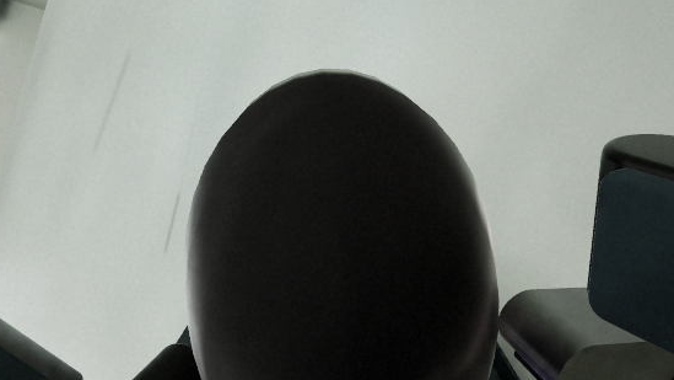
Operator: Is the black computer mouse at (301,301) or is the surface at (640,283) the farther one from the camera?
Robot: The black computer mouse at (301,301) is further.
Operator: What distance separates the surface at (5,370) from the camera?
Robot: The camera is 108 millimeters from the surface at (5,370).
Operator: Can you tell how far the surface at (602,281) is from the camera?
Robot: About 103 millimeters from the camera.
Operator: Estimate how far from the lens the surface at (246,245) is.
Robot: It's roughly 141 millimeters from the lens.
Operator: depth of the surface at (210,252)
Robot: Roughly 148 millimeters.
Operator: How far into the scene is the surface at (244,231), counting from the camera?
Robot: The camera is 141 millimeters from the surface at (244,231).
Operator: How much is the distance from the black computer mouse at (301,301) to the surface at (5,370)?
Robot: About 53 millimeters apart.
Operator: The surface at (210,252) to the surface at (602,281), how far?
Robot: I get 76 millimeters.
